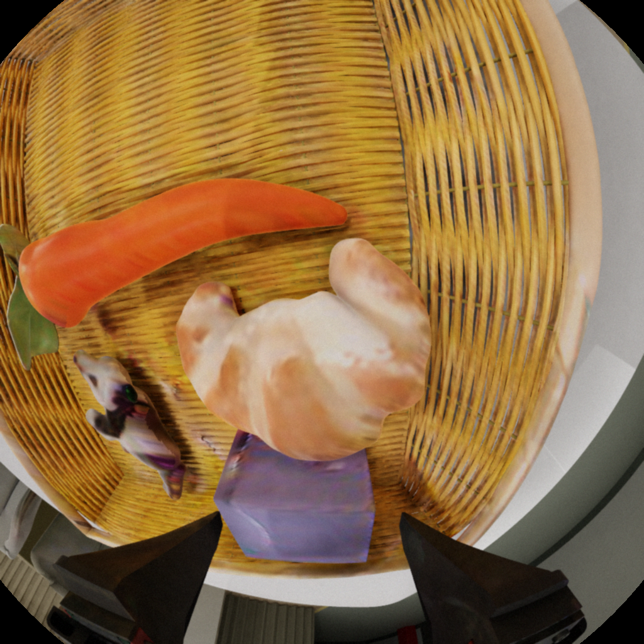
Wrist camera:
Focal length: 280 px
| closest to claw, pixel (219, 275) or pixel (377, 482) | pixel (377, 482) |
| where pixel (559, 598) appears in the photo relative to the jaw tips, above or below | below |
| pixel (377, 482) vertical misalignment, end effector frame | down 13 mm |
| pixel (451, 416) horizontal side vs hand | right |
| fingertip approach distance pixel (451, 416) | 7 mm |
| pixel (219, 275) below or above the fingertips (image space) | above |
